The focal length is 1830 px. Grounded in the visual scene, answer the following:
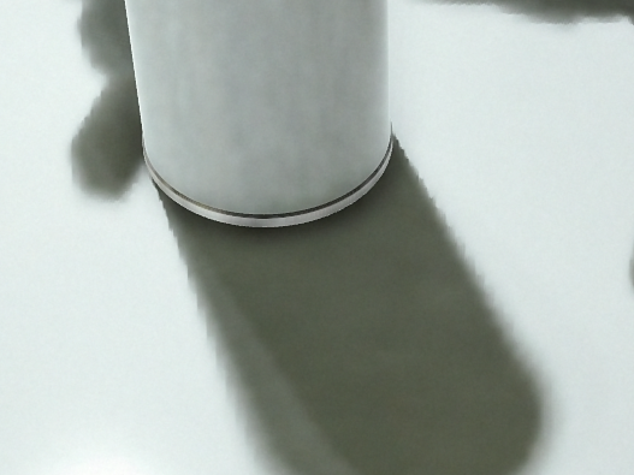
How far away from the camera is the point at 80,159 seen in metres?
0.304

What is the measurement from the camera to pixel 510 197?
0.961 ft

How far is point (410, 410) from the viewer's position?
0.263 meters

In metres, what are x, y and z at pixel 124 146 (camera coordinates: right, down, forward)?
(-0.032, -0.015, 0.305)

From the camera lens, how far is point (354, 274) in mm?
282

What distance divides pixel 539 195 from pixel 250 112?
0.051 metres

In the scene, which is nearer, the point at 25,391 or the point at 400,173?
the point at 25,391

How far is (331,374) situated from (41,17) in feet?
0.329

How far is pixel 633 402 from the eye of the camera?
0.861 ft

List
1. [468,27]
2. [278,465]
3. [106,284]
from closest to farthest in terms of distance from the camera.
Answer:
[278,465]
[106,284]
[468,27]

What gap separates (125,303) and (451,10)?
86 millimetres

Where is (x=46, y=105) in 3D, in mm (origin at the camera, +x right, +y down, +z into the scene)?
(-46, -23, 314)

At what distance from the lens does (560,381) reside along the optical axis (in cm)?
26.6

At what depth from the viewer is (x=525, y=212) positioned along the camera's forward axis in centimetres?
29.0

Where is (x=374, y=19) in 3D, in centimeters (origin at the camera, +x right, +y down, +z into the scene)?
(0.9, -3.3, 27.4)

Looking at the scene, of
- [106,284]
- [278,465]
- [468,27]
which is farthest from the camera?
[468,27]

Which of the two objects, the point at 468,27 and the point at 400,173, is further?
the point at 468,27

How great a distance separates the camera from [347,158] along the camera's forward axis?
0.285 metres

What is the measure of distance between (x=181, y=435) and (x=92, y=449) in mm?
13

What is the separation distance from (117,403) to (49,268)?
0.030m

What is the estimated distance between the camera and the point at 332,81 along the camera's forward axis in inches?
10.75

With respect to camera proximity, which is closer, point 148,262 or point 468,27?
point 148,262

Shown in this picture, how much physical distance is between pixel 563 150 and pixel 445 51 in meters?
0.031
